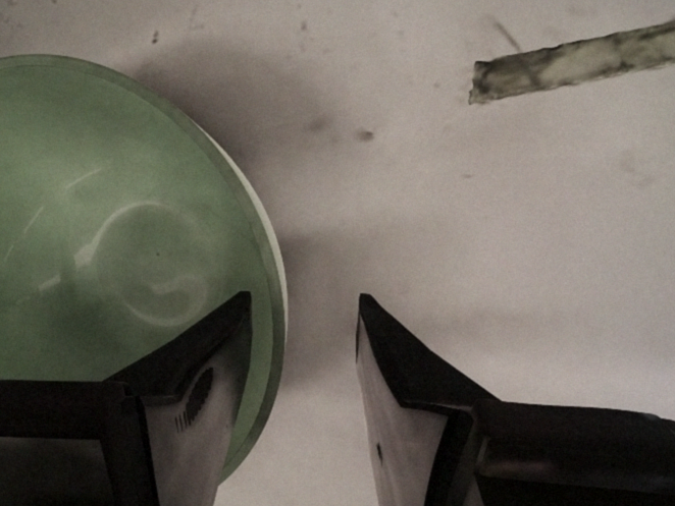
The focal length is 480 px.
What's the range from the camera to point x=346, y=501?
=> ~188 mm
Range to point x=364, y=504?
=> ~186 mm
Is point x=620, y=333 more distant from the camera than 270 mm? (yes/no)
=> no
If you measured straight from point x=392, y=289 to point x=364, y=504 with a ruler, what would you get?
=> ~89 mm
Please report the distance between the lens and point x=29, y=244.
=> ~176 mm
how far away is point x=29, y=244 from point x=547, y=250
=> ~186 mm
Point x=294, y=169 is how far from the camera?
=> ~167 mm
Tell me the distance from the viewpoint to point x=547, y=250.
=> ~156 mm
